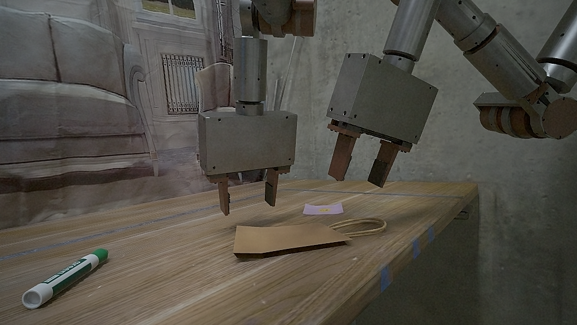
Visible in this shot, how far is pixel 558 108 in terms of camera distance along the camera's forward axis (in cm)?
45.1

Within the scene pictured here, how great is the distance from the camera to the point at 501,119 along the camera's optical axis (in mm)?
526

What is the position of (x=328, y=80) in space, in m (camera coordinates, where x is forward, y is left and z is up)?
(1.082, -0.143, 0.296)

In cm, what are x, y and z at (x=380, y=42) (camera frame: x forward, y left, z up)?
(93.8, -28.8, 37.5)

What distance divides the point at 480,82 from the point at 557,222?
371mm

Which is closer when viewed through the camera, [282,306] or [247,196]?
[282,306]

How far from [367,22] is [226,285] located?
3.061 ft

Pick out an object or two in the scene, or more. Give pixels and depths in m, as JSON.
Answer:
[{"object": "brown paper bag", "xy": [309, 234], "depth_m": 0.419}, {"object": "light purple paper note", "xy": [336, 209], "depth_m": 0.585}]

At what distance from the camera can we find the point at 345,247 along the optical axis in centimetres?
37.4

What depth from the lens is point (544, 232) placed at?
2.304 ft

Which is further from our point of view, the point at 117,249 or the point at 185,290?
the point at 117,249

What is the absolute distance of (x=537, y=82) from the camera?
43.2 centimetres

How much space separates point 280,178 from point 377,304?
59.6 cm

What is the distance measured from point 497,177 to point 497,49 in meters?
0.46

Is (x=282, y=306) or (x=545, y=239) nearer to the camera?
(x=282, y=306)

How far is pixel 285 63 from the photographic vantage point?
121.7 cm

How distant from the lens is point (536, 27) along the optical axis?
0.69 meters

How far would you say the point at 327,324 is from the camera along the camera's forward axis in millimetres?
229
